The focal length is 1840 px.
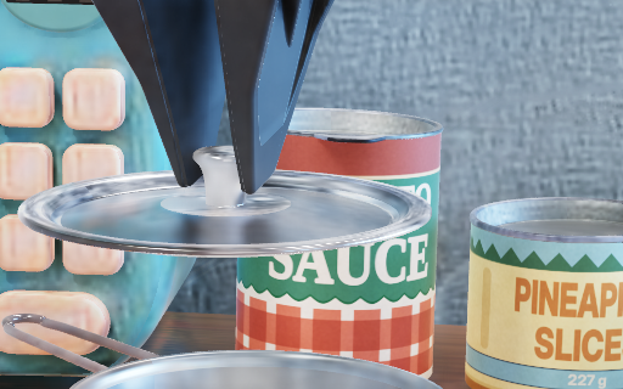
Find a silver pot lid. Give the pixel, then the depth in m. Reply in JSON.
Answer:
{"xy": [240, 226], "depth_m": 0.422}

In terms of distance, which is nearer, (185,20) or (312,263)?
(185,20)

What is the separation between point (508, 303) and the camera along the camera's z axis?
0.567 m

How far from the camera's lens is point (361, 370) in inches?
19.83

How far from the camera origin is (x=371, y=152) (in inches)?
22.21

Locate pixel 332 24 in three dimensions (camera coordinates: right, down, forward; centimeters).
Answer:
(0.8, -6.2, 66.8)

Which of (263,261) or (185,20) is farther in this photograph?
(263,261)

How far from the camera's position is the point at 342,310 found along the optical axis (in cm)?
57.1

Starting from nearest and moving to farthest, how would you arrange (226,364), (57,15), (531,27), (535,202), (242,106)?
1. (242,106)
2. (226,364)
3. (57,15)
4. (535,202)
5. (531,27)

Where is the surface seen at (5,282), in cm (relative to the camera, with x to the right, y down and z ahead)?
(-9.4, 2.7, 56.9)

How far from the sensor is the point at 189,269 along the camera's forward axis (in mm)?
640

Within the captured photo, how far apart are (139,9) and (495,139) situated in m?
0.271

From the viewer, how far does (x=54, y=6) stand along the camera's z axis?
21.72 inches

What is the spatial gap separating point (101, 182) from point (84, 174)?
0.086 m

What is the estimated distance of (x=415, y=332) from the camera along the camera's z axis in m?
0.585

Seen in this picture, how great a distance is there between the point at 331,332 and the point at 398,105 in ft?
0.416

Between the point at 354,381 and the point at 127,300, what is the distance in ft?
0.310

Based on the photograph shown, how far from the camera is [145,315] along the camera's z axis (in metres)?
0.569
